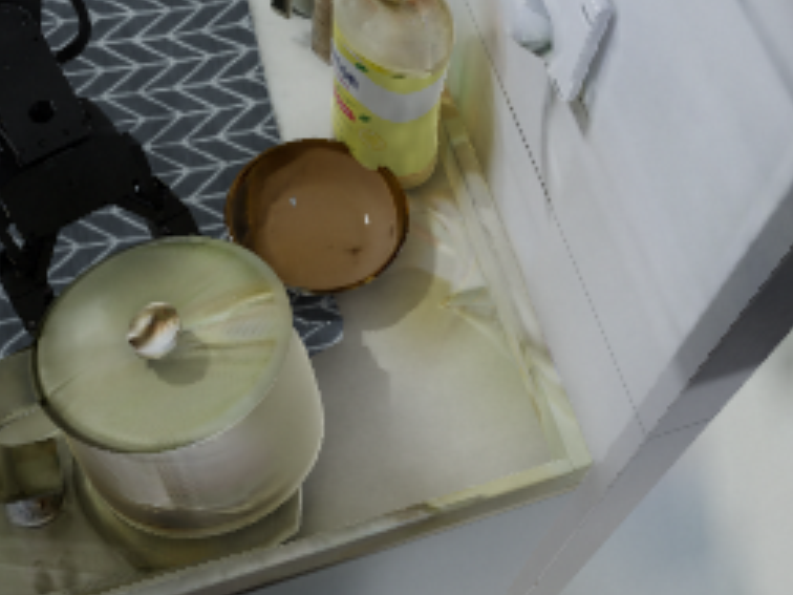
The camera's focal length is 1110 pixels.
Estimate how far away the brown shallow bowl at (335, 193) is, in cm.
89.6
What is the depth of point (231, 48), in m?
0.96
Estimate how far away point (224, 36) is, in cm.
96.6
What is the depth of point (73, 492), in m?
0.73
